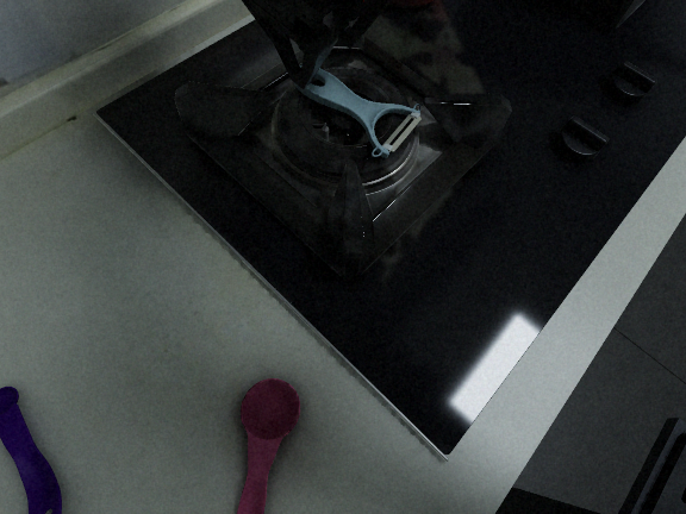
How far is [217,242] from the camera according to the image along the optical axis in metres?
0.358

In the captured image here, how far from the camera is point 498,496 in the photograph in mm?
285

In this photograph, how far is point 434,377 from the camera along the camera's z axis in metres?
0.311

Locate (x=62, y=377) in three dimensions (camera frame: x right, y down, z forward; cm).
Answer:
(-20.9, 9.1, 30.9)

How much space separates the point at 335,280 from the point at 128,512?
0.216 m

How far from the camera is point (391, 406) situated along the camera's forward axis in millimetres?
302

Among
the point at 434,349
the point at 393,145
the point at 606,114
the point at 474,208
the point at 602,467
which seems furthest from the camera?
the point at 602,467

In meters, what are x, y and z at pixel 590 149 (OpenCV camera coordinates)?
(0.250, -0.109, 0.392)

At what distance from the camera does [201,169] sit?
14.97 inches

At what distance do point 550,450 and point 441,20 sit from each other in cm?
106.0

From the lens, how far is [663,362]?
1132 mm

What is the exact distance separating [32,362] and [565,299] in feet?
1.431

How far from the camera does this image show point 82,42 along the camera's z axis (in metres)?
0.382

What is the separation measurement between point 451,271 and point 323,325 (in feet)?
0.401

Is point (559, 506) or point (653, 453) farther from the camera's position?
point (559, 506)

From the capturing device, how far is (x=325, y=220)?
34.2 cm

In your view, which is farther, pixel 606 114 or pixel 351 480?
pixel 606 114
